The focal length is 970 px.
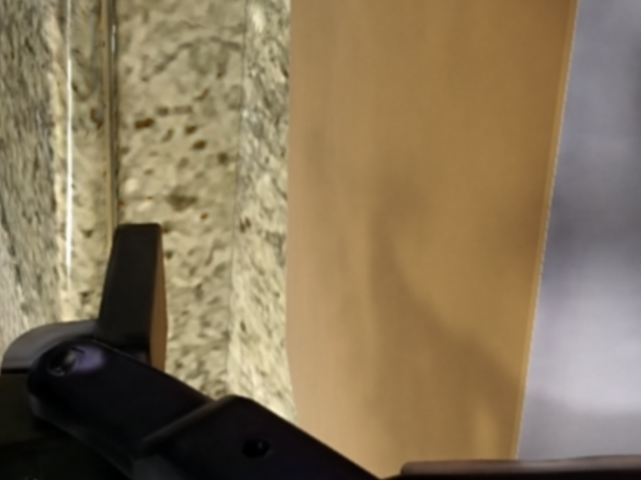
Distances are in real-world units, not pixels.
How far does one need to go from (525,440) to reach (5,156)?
578 mm

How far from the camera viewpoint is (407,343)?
0.202 m

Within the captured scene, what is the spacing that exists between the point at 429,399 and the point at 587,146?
82 millimetres

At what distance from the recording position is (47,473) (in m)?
0.110

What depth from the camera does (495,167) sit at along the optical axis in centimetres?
13.8

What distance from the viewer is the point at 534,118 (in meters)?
0.122

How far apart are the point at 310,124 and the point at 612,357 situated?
0.243 meters

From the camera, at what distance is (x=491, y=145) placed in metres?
0.140

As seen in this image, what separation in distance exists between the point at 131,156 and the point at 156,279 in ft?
1.403

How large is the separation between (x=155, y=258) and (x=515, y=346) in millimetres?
53

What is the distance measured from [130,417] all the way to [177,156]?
47.8 cm

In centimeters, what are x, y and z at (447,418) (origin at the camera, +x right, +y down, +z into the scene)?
(2.2, 3.1, 17.2)

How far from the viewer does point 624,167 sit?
115 millimetres

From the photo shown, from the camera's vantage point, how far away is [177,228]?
59.9cm

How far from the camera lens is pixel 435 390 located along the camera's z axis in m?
0.180

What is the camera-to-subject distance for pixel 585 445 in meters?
0.134

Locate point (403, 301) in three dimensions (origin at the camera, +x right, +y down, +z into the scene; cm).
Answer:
(1.7, 1.3, 20.4)

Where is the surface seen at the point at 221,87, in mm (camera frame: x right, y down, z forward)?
(-58, -89, 559)
